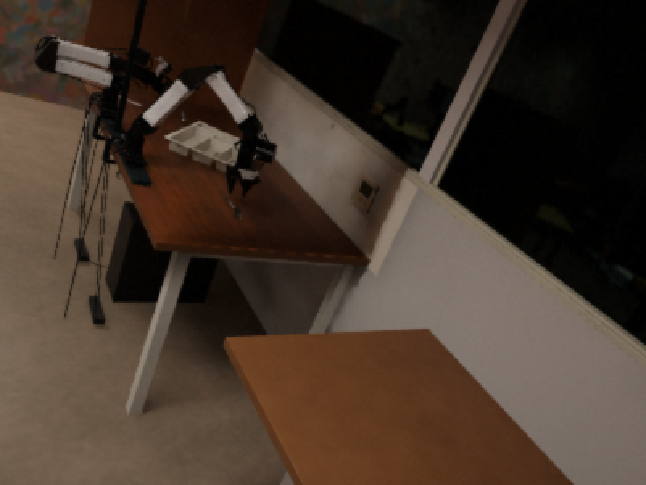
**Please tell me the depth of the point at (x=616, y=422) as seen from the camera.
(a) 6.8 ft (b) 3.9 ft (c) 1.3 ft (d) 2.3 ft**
(b)

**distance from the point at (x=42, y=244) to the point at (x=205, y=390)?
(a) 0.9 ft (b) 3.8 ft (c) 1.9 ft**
(b)

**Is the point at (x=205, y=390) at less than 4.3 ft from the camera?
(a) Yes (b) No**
(b)

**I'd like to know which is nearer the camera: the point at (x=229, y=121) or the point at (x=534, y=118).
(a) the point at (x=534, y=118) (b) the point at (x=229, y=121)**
(a)

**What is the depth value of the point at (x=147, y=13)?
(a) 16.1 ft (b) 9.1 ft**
(b)

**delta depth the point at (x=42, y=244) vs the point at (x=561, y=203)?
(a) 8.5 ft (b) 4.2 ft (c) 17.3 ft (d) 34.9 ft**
(b)

